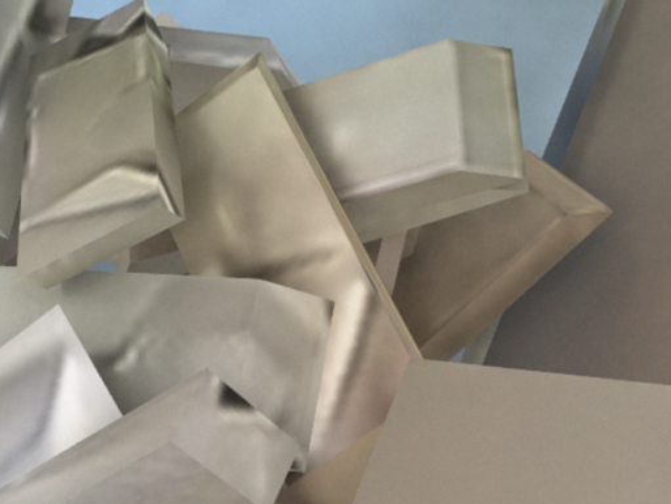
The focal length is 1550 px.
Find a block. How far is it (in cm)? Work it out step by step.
Pixel: (398, 145)
Opposite edges: (392, 56), (434, 204)
Span in the image = √((434 - 392)² + (204 - 56)²) = 154 px
True span ≈ 3.1 cm
Distance from the camera = focal length · true span / span in the image = 1550 · 3.1 / 154 = 31.2 cm
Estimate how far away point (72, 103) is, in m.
0.32
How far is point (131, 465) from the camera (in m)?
0.25
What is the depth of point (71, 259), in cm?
27.8
